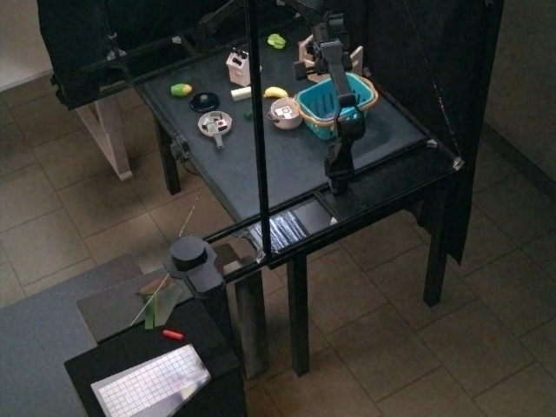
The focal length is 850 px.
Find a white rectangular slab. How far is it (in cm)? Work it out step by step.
Position in the image: (123, 391)
Opposite edges: (103, 411), (206, 369)
Span in the image = √((206 - 103)² + (411 - 369)²) = 111 px
Actual span ≈ 33.1 cm
Distance from the camera = focal length × actual span / span in the image = 850 × 33.1 / 111 = 253.5 cm
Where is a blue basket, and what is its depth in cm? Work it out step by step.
Position in the image: (301, 102)
Opposite edges: (311, 87), (333, 136)
Span in the image = √((333 - 311)² + (136 - 87)²) = 54 px
Actual span ≈ 18.8 cm
Distance from the camera = focal length × actual span / span in the image = 850 × 18.8 / 54 = 295.9 cm
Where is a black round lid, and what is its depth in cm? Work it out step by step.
Position in the image: (206, 103)
Opposite edges: (189, 102), (220, 102)
Span in the image = 220 - 189 = 31 px
Actual span ≈ 11.4 cm
Distance from the camera = focal length × actual span / span in the image = 850 × 11.4 / 31 = 312.6 cm
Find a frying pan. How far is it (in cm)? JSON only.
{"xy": [214, 135], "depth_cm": 295.8}
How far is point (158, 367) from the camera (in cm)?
262.9
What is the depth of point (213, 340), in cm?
271.4
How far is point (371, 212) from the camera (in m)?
2.698
